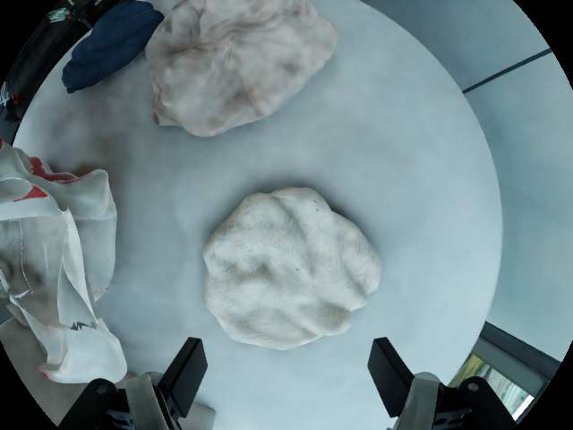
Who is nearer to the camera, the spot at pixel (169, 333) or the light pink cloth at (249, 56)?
The light pink cloth at (249, 56)

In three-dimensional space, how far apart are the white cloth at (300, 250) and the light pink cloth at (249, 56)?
About 16.4 cm

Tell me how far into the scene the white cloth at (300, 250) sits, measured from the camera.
About 17.5 cm

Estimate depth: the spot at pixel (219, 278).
About 17.6 cm

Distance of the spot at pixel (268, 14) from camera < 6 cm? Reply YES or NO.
NO

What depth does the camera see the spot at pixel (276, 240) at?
About 17.1 cm

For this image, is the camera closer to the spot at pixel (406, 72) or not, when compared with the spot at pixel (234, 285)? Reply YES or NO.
NO

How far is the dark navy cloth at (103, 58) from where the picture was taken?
About 14.7 cm

